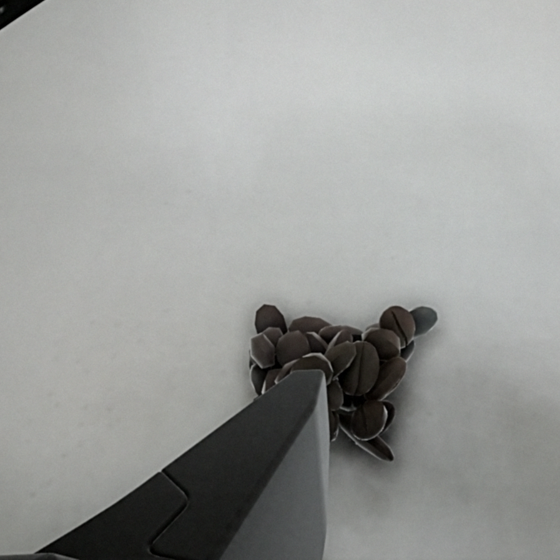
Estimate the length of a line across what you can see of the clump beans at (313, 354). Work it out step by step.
Actual size ≈ 2.9 cm
Opposite edges: (254, 336), (400, 382)
Apparent size = √((400 − 254)² + (382 − 336)²) = 153 px
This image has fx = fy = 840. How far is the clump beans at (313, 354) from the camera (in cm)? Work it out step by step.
Distance = focal length × actual size ÷ apparent size = 840 × 2.9 ÷ 153 = 15.9 cm
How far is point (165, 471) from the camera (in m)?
0.08
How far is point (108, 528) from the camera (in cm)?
6.6
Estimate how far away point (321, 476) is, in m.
0.10
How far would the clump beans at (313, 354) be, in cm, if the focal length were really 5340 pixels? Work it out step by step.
Distance = focal length × actual size ÷ apparent size = 5340 × 2.9 ÷ 153 = 101.2 cm
